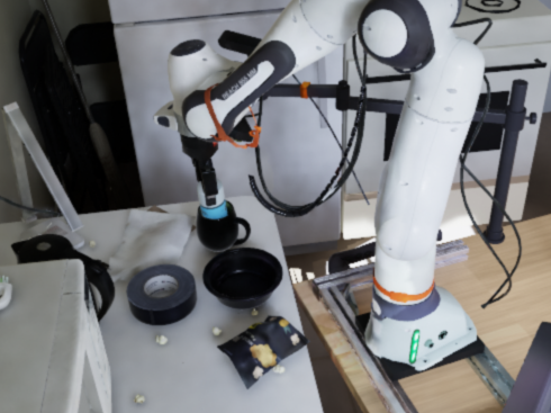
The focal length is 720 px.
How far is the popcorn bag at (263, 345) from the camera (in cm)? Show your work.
True size ≈ 14.8 cm
Edge pixels: (235, 365), (292, 325)
Size in pixels = √((292 - 235)² + (365 - 325)²) = 70 px
Depth = focal length · true size / size in pixels = 720 · 14.8 / 70 = 152.2 cm
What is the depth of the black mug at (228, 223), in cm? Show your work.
True size ≈ 12.7 cm
Edge pixels: (196, 231), (247, 220)
Size in pixels = √((247 - 196)² + (231 - 220)²) = 52 px
Depth = focal length · true size / size in pixels = 720 · 12.7 / 52 = 175.8 cm
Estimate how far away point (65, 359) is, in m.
1.10
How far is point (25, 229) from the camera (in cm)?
190.8
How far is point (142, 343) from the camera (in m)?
1.55
